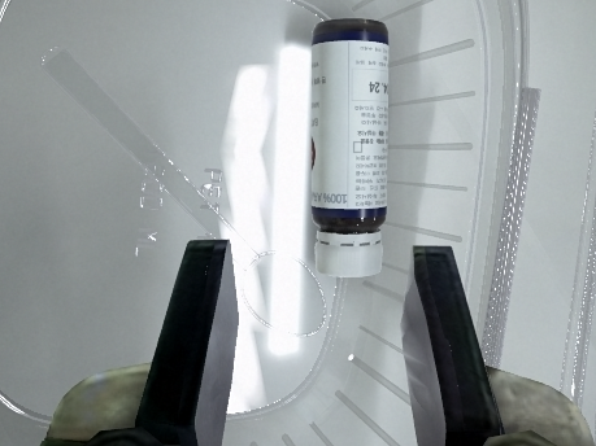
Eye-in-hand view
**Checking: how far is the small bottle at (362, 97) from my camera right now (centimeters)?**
18.0 centimeters.

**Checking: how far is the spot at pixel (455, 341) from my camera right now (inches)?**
3.3 inches.

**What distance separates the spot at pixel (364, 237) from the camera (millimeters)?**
188 millimeters.

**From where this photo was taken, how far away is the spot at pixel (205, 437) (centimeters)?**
8.4 centimeters.

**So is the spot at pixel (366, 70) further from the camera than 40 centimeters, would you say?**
No.

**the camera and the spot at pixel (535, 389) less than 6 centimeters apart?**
No.

